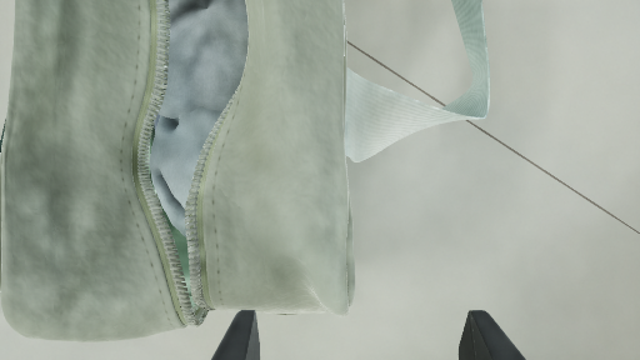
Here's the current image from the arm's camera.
**Euclidean distance, fingertips → the point at column 536, row 145, in metres? A rough figure will do.**
0.22 m.

**Teleop check — nudging the hand 0.4 m forward, would it still be short of the point at column 556, row 24? Yes or no?**
No.

**Ignoring left-right and up-down, how far ahead of the fingers along the approach axis is the point at column 24, row 103, in metres? A rough figure will do.**
0.05 m.

**In which direction and by how much should the end effector translate sideways to align with the point at column 24, row 103, in metres? A rough figure will do.**
Left by 0.08 m.

**What lateral correction lines the TCP up with the point at column 556, row 24, in metres? A rough figure will do.**
Right by 0.12 m.

